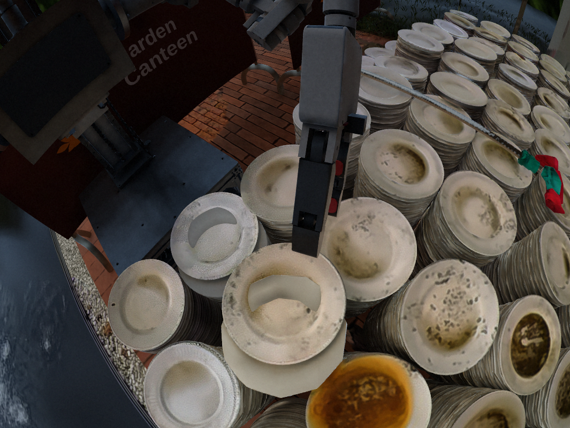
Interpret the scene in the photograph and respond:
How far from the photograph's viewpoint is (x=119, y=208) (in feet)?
2.553

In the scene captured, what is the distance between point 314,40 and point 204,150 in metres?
0.684

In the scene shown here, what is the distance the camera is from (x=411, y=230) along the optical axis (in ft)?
1.743

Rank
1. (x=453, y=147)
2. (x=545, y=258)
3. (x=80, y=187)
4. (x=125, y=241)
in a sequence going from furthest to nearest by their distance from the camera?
(x=80, y=187), (x=125, y=241), (x=453, y=147), (x=545, y=258)

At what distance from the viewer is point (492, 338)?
37.7cm

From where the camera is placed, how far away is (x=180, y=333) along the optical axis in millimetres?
528

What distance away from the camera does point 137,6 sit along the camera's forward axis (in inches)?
15.44

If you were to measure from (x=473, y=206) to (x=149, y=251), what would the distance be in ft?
2.906

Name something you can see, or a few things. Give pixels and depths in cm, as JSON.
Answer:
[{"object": "long thin rod", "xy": [556, 187], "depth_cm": 46.2}]

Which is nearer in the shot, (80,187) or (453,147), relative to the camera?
(453,147)

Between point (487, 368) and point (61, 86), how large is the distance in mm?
1073

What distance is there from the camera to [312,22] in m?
1.211

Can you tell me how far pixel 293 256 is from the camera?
51.0 cm

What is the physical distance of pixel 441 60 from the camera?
2.822 ft

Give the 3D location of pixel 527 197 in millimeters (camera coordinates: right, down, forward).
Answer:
(785, -46, 588)

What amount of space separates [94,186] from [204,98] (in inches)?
29.88

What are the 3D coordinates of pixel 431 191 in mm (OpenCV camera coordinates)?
(360, -53, 575)

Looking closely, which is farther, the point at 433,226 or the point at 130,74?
the point at 130,74
